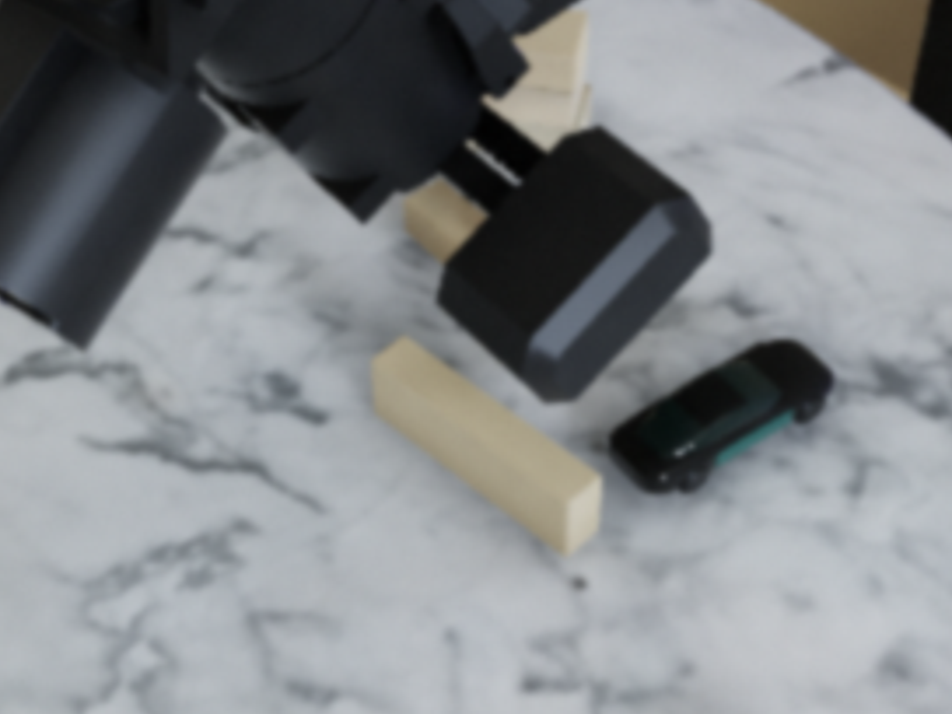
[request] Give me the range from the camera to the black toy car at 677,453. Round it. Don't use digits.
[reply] Fifty-three centimetres.
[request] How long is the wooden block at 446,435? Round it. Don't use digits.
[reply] Eight centimetres.
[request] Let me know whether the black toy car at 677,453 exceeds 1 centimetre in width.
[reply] Yes.
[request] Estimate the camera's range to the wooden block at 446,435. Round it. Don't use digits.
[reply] Fifty-three centimetres.
